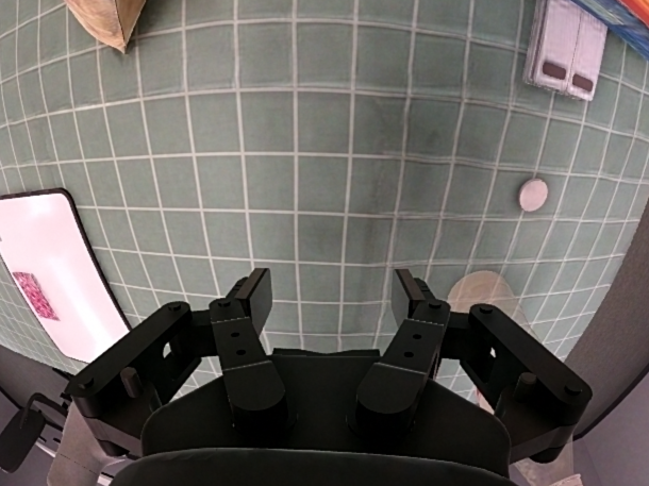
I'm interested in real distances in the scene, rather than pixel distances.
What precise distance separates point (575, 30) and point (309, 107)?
0.202 meters

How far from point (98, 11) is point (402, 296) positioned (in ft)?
0.705

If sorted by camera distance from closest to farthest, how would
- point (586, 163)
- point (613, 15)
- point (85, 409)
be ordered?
1. point (85, 409)
2. point (613, 15)
3. point (586, 163)

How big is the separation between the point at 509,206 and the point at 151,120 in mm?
292

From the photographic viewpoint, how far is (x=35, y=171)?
225mm

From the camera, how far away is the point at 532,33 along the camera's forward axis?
152 millimetres

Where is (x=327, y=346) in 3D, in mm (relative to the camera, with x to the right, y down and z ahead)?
(2, 111, 331)

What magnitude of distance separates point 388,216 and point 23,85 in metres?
0.354

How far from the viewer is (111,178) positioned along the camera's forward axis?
0.229 meters

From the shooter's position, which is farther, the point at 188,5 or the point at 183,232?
the point at 183,232

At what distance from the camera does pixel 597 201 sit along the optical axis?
225 millimetres

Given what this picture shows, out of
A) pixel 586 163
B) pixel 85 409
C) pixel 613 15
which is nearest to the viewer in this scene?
pixel 85 409

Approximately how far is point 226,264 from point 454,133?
0.705 feet

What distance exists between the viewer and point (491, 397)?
8.6 centimetres

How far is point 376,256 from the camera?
261 millimetres

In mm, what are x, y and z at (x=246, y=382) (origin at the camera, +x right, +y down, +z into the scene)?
(-17, 30, 63)

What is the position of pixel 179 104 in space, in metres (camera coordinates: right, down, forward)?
(-0.105, -0.096, 0.195)

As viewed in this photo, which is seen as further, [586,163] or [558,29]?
[586,163]

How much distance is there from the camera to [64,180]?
0.755 ft

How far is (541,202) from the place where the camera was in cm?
22.1

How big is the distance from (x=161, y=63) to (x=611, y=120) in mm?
366

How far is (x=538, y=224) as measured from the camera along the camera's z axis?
0.241 m

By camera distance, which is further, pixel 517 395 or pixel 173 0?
pixel 173 0
